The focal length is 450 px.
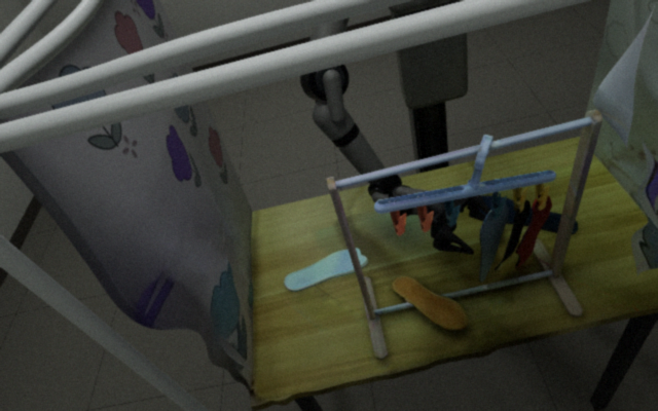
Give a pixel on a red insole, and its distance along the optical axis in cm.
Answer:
[543, 214], 90.2 cm

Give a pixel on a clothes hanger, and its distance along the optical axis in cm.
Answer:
[403, 202], 72.0 cm

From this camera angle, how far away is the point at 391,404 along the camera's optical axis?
64.36 inches

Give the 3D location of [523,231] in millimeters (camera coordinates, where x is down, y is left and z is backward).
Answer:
(65, -486, -1125)

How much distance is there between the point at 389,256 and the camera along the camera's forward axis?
1168mm

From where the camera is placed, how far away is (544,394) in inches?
60.73

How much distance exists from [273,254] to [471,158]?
149.3 centimetres

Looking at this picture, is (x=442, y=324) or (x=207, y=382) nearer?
(x=442, y=324)

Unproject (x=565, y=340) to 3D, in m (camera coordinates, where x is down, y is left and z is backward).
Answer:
(0.493, -0.864, -1.646)

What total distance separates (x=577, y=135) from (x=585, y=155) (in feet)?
5.960

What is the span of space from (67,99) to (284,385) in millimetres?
766

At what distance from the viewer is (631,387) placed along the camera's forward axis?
1.495 meters

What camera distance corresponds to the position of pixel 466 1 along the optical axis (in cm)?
35.3

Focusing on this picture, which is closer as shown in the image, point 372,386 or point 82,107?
point 82,107

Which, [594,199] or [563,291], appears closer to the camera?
[563,291]

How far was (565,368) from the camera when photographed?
158.2 centimetres

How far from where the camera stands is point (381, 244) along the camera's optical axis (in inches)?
47.28

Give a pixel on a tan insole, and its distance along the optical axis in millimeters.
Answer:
(432, 303), 1014 millimeters

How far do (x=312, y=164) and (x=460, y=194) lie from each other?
6.338 feet

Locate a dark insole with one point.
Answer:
[517,224]

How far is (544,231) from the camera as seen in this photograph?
111.2cm

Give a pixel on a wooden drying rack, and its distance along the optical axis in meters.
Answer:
[586, 156], 0.747 meters
